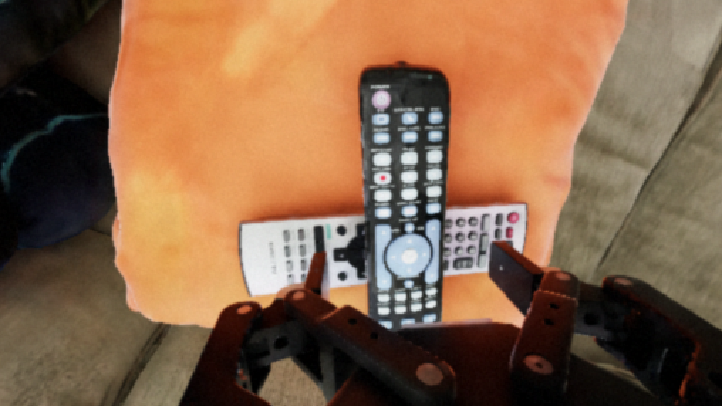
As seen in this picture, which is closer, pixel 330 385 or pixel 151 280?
pixel 330 385

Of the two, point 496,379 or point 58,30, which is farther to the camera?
point 58,30

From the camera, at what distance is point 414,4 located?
0.17 m

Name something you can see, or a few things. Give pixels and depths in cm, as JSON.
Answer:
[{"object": "black remote", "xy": [414, 169], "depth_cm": 15.7}]

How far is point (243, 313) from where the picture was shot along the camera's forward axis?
0.10 m

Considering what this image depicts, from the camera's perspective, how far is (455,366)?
0.08 m

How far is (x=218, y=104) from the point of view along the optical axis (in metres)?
0.18

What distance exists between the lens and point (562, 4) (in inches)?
7.35

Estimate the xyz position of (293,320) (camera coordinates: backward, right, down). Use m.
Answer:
(-0.107, -0.024, 0.041)

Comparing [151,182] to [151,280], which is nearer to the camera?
[151,182]

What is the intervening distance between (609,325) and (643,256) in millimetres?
499

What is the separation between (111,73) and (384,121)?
14.57 inches

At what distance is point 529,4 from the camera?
7.10 inches

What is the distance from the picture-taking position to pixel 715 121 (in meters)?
0.41

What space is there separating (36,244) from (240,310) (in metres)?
0.37

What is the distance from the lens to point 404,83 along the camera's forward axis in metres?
0.15

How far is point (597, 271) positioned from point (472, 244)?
1.409ft

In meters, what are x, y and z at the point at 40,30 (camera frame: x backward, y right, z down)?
(-0.226, -0.239, -0.129)
